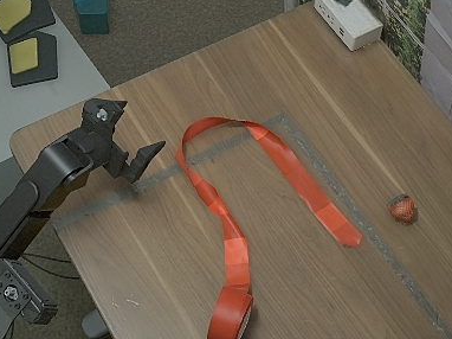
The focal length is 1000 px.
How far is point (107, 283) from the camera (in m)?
1.67
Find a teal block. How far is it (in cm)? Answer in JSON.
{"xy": [84, 4], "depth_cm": 302.4}
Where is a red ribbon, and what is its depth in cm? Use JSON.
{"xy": [234, 314], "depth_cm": 155.8}
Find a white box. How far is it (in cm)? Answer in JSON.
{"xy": [336, 8], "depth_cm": 199.1}
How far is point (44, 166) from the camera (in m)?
1.58
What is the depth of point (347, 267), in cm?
171.1
